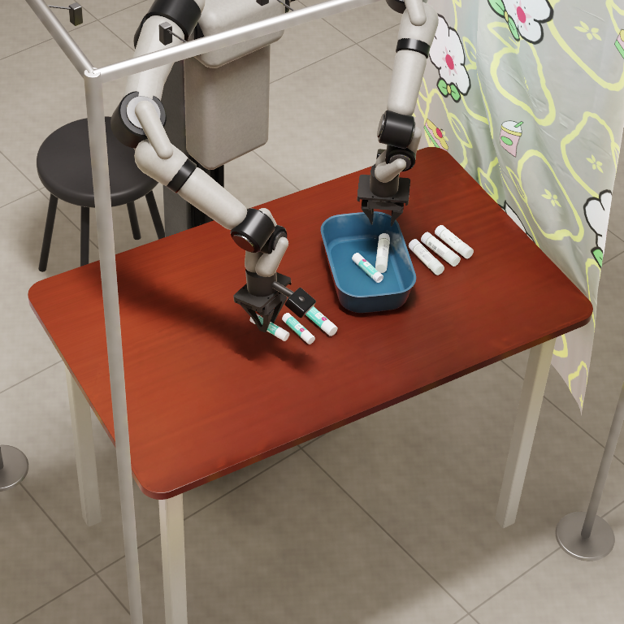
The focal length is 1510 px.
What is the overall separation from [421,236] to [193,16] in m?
0.714

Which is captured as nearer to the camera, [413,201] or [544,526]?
[413,201]

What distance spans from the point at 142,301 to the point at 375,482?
3.001 feet

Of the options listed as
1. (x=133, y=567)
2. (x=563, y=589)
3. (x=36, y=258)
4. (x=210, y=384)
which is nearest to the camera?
(x=133, y=567)

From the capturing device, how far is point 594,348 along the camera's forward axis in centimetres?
397.5

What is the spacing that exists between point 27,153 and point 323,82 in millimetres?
958

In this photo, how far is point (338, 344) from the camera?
2.936 m

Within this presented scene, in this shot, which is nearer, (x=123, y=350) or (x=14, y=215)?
(x=123, y=350)

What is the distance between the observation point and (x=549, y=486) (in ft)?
11.973

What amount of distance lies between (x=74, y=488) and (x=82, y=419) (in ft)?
1.318

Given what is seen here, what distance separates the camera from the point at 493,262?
311.5cm

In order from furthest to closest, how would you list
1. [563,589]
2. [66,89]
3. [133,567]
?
1. [66,89]
2. [563,589]
3. [133,567]

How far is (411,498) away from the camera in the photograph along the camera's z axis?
3.608 m

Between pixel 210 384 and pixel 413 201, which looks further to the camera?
pixel 413 201

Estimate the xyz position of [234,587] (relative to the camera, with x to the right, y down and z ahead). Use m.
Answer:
(-0.176, 0.623, 3.413)

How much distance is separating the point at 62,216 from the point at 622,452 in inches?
66.16

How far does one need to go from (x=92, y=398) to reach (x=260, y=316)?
35.4 cm

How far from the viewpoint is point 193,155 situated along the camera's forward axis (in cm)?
316.7

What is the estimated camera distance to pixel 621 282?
4.155 meters

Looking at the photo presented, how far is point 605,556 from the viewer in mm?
3511

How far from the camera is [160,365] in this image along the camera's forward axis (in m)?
2.881

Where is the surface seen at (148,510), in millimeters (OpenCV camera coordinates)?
(-386, 469, 3553)

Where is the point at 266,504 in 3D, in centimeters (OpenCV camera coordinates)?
(-10.7, 45.8, 357.8)
